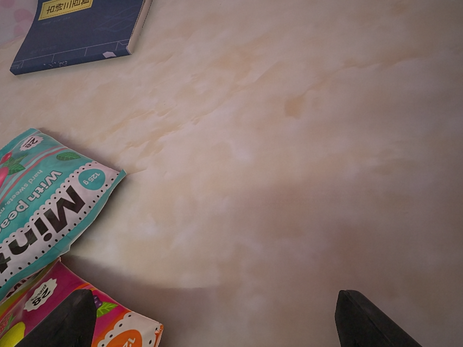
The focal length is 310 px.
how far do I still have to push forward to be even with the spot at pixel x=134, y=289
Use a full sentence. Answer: Measured along the approach axis, the fingertips are short of the spot at pixel x=134, y=289 by 0.076 m.
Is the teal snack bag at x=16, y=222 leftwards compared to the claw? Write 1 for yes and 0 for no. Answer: 1
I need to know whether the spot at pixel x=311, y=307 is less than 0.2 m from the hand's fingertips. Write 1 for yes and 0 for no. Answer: 1
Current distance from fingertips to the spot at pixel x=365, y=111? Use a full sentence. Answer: The straight-line distance between the gripper tips and the spot at pixel x=365, y=111 is 0.177 m.
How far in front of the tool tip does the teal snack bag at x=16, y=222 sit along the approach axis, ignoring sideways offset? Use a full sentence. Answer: The forward distance from the fingertips along the tool axis to the teal snack bag at x=16, y=222 is 0.108 m.
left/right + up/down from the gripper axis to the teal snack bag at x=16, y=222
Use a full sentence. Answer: The sideways and vertical offset from the gripper's axis to the teal snack bag at x=16, y=222 is 0.136 m left and 0.059 m down.
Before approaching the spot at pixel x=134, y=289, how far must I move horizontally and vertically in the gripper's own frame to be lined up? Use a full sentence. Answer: The alignment correction needed for the spot at pixel x=134, y=289 in the gripper's frame is 0.048 m left and 0.089 m down.
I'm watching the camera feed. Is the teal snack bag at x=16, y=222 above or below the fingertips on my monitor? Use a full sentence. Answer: The teal snack bag at x=16, y=222 appears above the fingertips in the photo.
